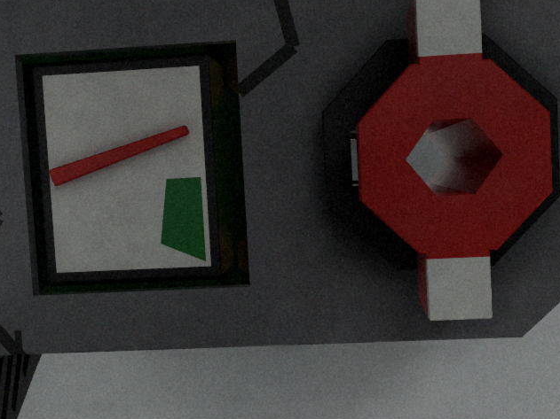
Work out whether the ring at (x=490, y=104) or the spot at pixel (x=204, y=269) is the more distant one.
The spot at pixel (x=204, y=269) is the more distant one.
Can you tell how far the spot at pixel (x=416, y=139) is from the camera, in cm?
Roughly 11.4 cm.
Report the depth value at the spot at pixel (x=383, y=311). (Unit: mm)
The camera is 140 mm from the spot at pixel (x=383, y=311).
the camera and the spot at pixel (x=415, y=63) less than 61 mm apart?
no
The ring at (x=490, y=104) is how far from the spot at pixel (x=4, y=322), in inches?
It's about 4.1 in.
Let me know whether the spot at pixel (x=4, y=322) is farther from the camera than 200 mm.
no
